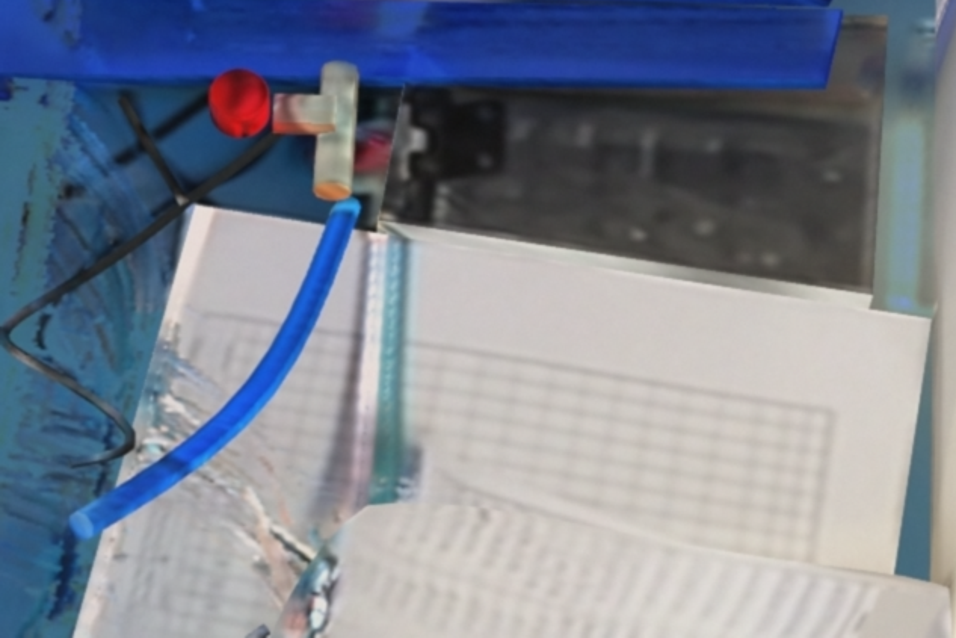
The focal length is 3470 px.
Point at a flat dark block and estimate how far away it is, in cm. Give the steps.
Location: (816, 156)
Edge pixels: (394, 135), (880, 162)
Apparent span = √((880 - 394)² + (162 - 135)²) = 487 px
Actual span ≈ 15.1 cm
Distance = focal length × actual span / apparent span = 3470 × 15.1 / 487 = 107.6 cm
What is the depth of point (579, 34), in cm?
108.1
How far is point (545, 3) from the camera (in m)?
1.086
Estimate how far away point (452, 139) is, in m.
1.071
